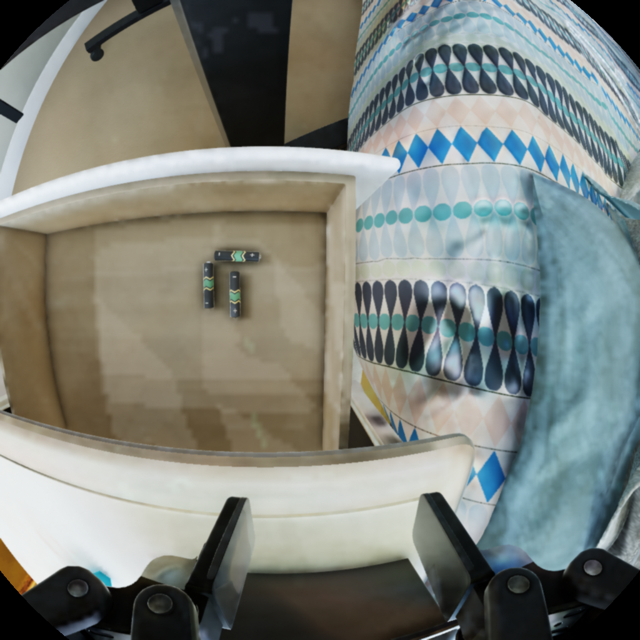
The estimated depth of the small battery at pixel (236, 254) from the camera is 24.2 cm.
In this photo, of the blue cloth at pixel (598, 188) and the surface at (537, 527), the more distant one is the blue cloth at pixel (598, 188).
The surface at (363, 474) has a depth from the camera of 12.2 cm.
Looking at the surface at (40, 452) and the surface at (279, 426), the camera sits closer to the surface at (40, 452).
